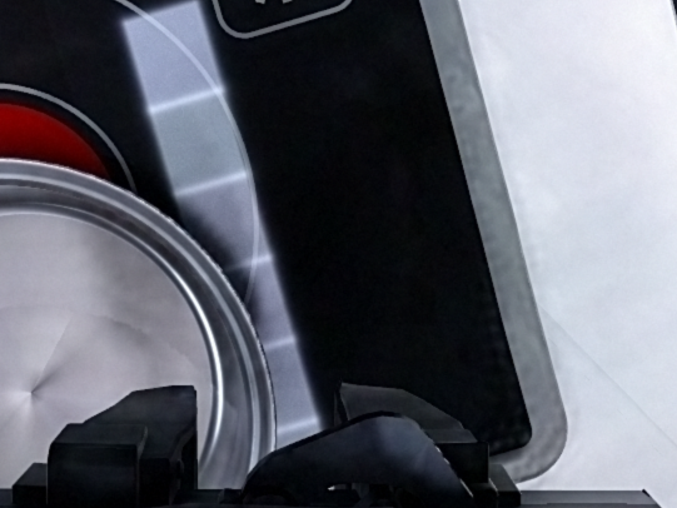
<question>What's the camera depth reading for the point at [356, 479], in millimeters? Digits only.</question>
<answer>131</answer>
<question>What is the depth value of the point at [554, 19], in millimeters? Digits only.</question>
<answer>231</answer>
<question>Camera distance of the point at [232, 128], in millimeters? Digits only.</question>
<answer>225</answer>
<question>What's the camera depth reading for the point at [646, 328], in millimeters? Digits only.</question>
<answer>241</answer>
<question>Are the camera and the point at [513, 184] separated by more than 100 mm? Write 1 for yes and 0 for no.</question>
<answer>1</answer>
